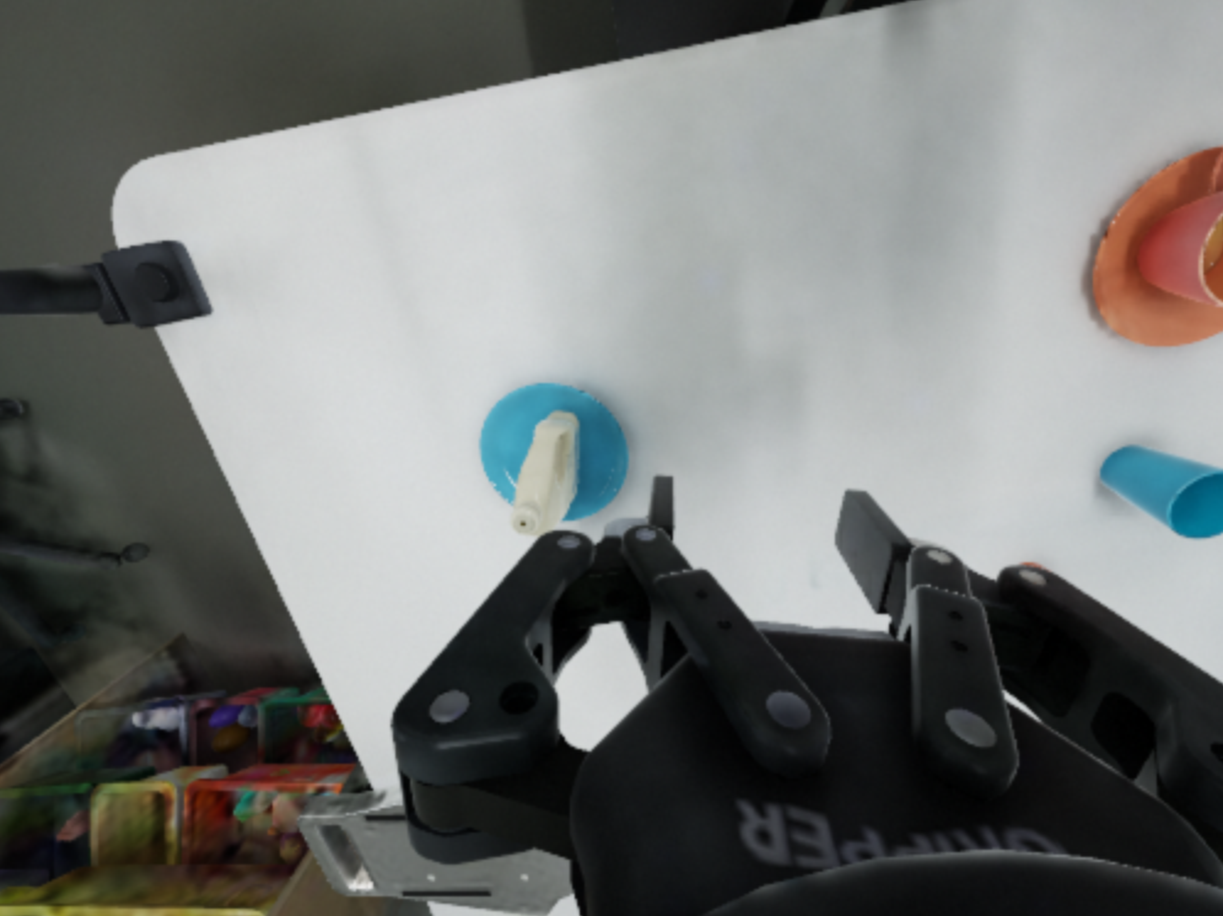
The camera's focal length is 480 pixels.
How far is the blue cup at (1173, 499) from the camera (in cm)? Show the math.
True size ≈ 4.0 cm
Endpoints: (1166, 525), (1185, 457)
Size in the image = √((1185 − 1166)² + (525 − 457)²) = 71 px
Depth = focal length × true size / size in the image = 480 × 4.0 / 71 = 27.0 cm
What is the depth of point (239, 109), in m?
0.94
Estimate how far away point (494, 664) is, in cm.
7.9
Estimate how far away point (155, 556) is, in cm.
133.3
